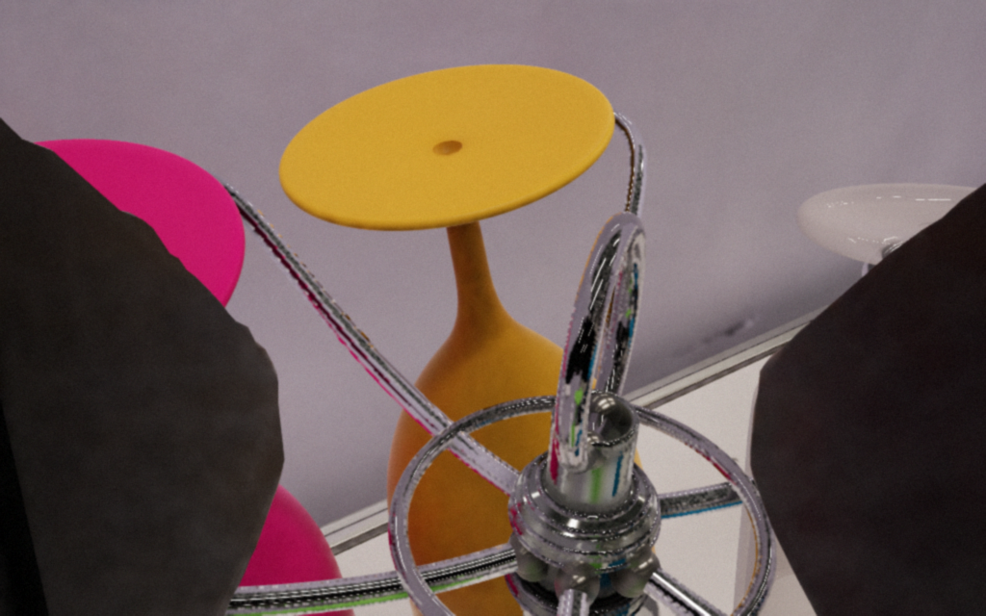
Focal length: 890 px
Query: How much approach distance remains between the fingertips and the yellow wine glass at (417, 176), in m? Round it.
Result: 0.10 metres
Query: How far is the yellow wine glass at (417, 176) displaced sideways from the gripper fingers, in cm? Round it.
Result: left 2 centimetres
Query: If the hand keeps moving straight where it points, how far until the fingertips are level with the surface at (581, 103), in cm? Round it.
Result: 12 centimetres
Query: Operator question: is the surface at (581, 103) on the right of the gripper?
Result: yes
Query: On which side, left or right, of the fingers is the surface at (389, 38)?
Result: left
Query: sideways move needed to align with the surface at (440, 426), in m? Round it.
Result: left 0.01 metres
